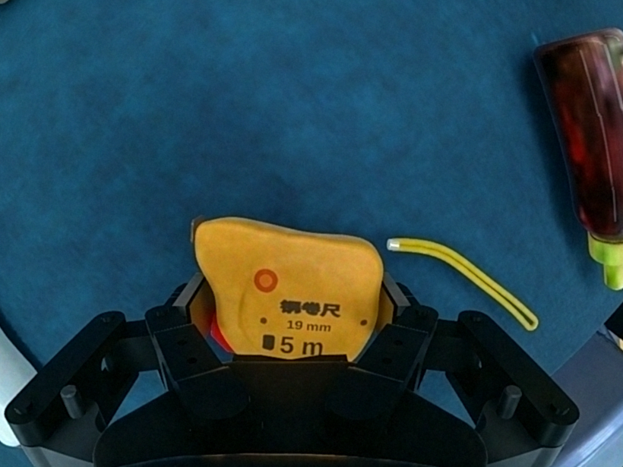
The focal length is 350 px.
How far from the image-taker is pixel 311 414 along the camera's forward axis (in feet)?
0.215

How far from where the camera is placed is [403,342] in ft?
0.273

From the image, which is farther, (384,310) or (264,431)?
(384,310)

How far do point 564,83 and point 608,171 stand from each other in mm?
50

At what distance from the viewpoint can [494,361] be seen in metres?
0.081

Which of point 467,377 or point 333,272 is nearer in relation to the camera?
point 467,377

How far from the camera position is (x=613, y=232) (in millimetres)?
142

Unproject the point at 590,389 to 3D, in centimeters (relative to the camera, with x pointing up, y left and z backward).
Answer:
(-18.1, -34.2, -29.1)

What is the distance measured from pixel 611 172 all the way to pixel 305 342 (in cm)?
17.6

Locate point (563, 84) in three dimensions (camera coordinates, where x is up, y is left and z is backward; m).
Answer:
(0.076, -0.126, -0.130)

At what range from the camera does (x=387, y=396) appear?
0.197 feet

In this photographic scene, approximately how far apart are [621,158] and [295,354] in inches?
7.35

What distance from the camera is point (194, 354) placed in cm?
7.6

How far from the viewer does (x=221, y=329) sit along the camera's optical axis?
0.137 metres

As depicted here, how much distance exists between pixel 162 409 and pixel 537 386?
90 mm

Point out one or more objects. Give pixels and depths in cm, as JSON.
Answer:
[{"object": "dark red bottle", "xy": [579, 70], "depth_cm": 11.8}, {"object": "yellow tape measure", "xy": [315, 299], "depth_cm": 13.0}]

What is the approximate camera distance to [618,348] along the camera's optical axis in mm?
301

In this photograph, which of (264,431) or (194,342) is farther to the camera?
(194,342)
